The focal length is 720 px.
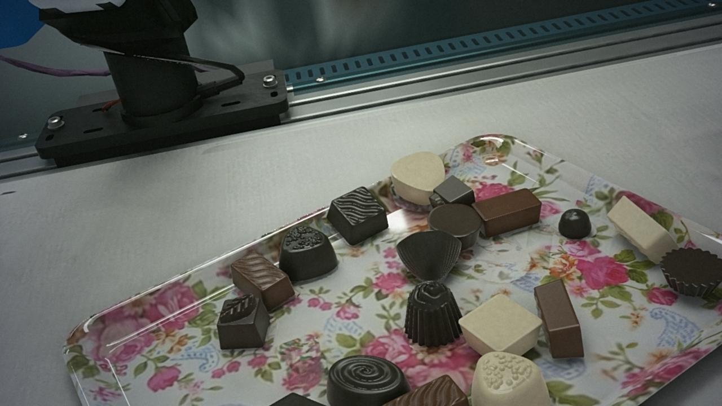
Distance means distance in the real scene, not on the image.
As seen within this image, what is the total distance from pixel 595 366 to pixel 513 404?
5.2 centimetres

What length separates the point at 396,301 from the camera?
0.366m

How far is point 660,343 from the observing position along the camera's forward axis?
1.044 feet

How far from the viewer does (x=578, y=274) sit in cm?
36.4

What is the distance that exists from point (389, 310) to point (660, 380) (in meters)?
0.130

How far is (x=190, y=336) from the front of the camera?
36.6 cm

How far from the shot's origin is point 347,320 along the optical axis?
0.360 metres

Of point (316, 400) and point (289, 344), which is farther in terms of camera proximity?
point (289, 344)

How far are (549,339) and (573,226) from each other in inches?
3.63

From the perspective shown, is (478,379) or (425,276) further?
(425,276)

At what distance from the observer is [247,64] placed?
66.8cm

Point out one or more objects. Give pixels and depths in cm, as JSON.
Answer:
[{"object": "dark square chocolate", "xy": [363, 214], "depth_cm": 40.7}, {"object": "dark round chocolate", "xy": [435, 305], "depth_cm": 32.8}, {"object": "brown bar chocolate", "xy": [256, 279], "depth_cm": 37.2}, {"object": "cream bar chocolate", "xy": [636, 234], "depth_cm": 35.9}]

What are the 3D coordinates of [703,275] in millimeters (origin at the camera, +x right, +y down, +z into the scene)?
(157, 33, 330)

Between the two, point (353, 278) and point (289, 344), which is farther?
point (353, 278)

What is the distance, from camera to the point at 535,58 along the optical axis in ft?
2.030

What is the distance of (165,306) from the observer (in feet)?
1.255

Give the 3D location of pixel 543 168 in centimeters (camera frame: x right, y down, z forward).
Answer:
(11.1, -2.1, 43.8)

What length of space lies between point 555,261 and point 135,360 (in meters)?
0.219
